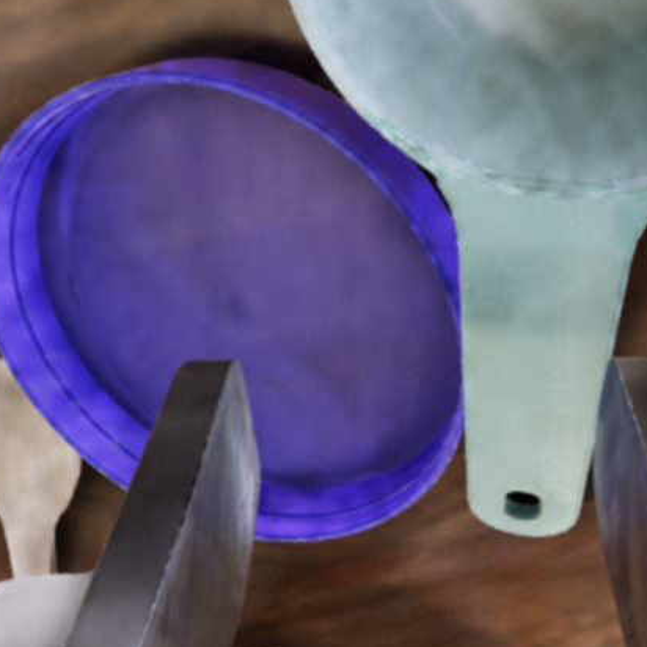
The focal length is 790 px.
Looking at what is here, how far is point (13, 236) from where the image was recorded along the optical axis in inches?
6.26

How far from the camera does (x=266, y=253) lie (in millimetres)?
149

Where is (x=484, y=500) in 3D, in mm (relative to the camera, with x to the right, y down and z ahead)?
(31, 34, 151)

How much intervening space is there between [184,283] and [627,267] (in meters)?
0.089

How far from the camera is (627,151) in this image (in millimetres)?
97

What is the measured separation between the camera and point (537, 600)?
0.172 m

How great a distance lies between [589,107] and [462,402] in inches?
2.06

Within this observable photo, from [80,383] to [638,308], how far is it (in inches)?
4.58

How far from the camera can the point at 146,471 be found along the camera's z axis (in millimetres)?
76

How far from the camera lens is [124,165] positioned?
0.150 m

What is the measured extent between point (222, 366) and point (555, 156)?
0.166ft

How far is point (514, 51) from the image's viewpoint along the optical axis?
0.360ft

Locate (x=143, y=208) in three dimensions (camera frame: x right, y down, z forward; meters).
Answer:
(-0.033, -0.021, 0.154)

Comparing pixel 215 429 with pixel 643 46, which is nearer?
pixel 215 429

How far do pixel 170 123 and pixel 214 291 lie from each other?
1.28 inches

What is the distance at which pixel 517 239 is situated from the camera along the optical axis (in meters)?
0.101

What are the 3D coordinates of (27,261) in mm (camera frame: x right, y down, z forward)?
(-57, -12, 166)

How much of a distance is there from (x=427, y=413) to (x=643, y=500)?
0.083 meters

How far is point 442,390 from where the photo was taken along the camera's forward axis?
15.0 cm
